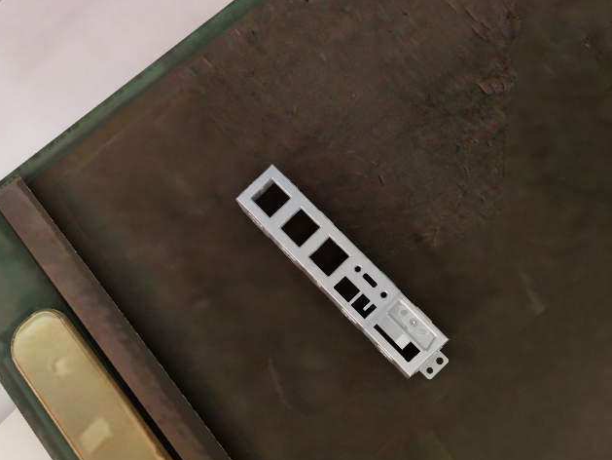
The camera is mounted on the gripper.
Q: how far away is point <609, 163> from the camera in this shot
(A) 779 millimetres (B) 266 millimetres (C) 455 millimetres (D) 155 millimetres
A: C
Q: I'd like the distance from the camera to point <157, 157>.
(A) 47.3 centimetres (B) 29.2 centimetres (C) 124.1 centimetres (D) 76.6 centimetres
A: A
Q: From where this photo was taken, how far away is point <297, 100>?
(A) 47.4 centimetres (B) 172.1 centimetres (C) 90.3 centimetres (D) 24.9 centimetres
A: A
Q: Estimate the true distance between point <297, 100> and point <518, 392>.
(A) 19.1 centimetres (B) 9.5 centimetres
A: A
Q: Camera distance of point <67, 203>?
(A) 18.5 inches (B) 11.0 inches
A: A
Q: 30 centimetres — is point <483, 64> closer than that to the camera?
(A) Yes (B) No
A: B
